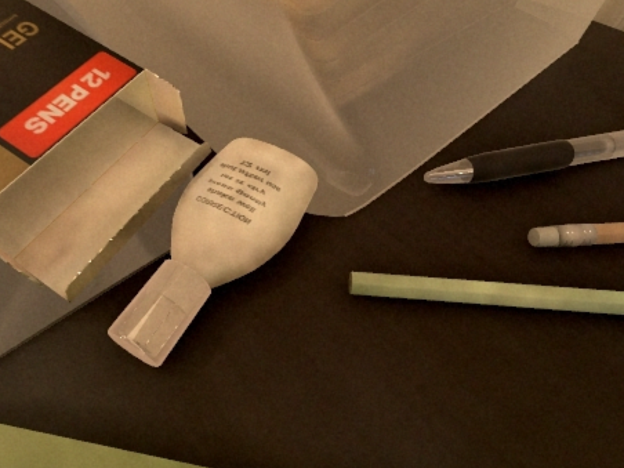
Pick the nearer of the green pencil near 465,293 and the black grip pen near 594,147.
The green pencil.
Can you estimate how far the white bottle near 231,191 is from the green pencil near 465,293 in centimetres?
7.7cm.
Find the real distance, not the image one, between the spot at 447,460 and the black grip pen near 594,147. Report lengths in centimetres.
12.7cm.
